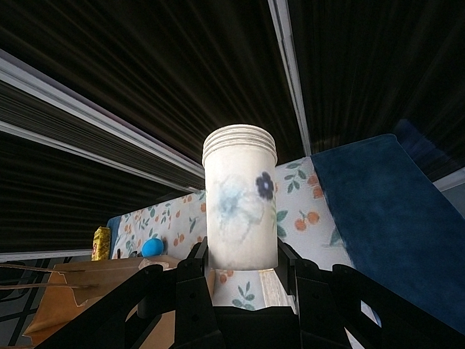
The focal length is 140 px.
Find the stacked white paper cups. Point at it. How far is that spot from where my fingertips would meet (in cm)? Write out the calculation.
Where the fingertips would meet: at (241, 249), depth: about 12.2 cm
Stacked white paper cups: at (240, 209), depth: about 9.5 cm
Forward = object depth - fingertip depth = 9.5 - 12.2 = -2.7 cm
Right of the fingertips: about -0.2 cm
Down from the fingertips: about -4.0 cm
Total distance = sqrt(forward^2 + right^2 + down^2) = sqrt((-2.7)^2 + (-0.2)^2 + (-4.0)^2) = 4.8 cm
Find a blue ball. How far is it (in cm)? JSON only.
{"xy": [152, 246], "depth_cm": 44.9}
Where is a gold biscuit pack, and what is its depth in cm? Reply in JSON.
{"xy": [102, 252], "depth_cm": 64.6}
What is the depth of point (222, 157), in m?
0.11
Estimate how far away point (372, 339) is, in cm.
6.1
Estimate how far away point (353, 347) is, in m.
0.21
